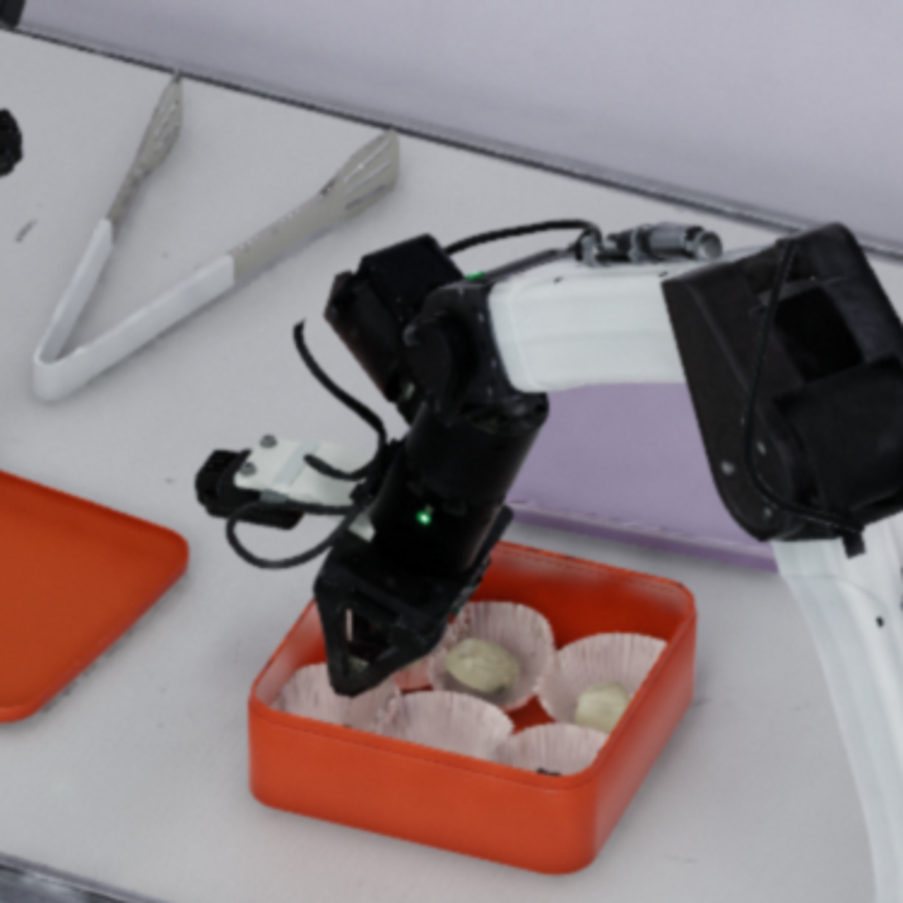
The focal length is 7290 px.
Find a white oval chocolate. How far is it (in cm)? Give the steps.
Position in the image: (465, 656)
Edges: (447, 653), (517, 677)
Apparent size = sqrt((517 - 447)^2 + (677 - 653)^2) = 74 px
Physical size: about 3.8 cm
Distance from the camera = focal length * physical size / apparent size = 7290 * 3.8 / 74 = 374.4 cm
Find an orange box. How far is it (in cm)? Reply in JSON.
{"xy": [586, 591], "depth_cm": 372.7}
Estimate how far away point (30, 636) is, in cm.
375.9
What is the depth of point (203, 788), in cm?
365.5
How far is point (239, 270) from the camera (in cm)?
401.9
